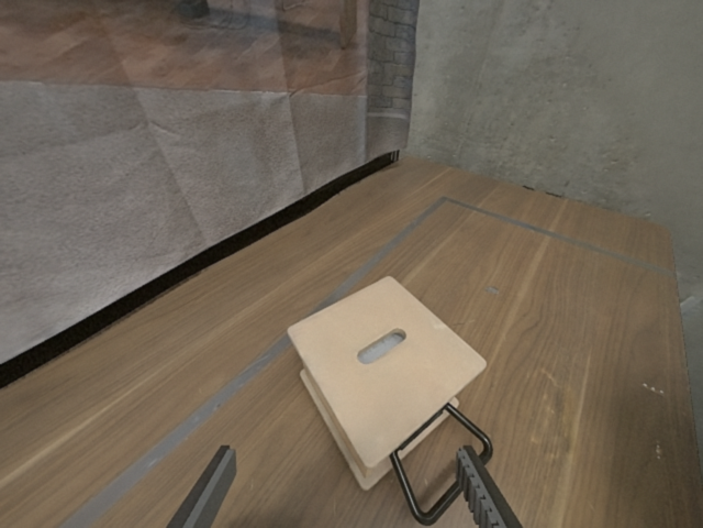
camera distance difference pixel (107,100) vs the wooden box located at (357,411):
0.071m.
camera distance difference pixel (105,268) vs pixel (338,493):
0.089m.
camera distance difference pixel (447,168) vs the drawer located at (397,463):
0.651m.
depth to pixel (55,444):
0.297m.
